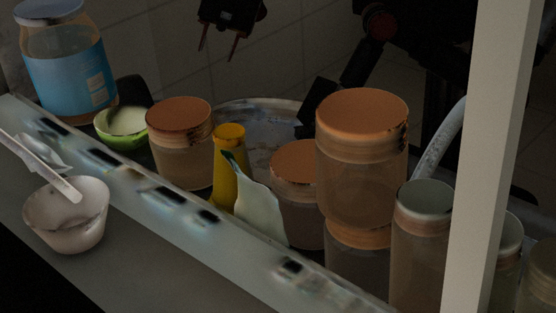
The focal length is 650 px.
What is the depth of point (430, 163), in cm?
66.2
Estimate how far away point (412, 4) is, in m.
1.47
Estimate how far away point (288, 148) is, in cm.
55.1
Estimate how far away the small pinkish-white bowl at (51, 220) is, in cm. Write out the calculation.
True span ≈ 7.6 cm
Edges: (43, 239), (102, 181)
Span in pixels = sqrt((102 - 43)^2 + (239 - 181)^2) = 83 px
Depth = focal length * true span / span in pixels = 650 * 7.6 / 83 = 59.5 cm
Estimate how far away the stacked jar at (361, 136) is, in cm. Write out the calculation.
True span ≈ 9.9 cm
Edges: (359, 229), (363, 87)
Span in pixels = sqrt((363 - 359)^2 + (229 - 87)^2) = 142 px
Depth = focal length * true span / span in pixels = 650 * 9.9 / 142 = 45.3 cm
